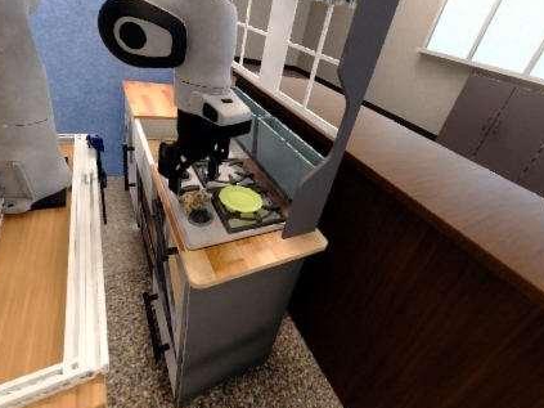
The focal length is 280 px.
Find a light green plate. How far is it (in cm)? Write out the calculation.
Location: (242, 194)
Endpoints: (220, 193), (262, 204)
Apparent span = √((262 - 220)² + (204 - 193)²) = 43 px
True span ≈ 9.2 cm
Depth = focal length × true span / apparent span = 280 × 9.2 / 43 = 59.9 cm
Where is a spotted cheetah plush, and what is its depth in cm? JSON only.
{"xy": [194, 204], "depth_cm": 55.3}
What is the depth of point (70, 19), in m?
1.028
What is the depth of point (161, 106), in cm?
104.3
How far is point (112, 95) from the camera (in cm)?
122.4
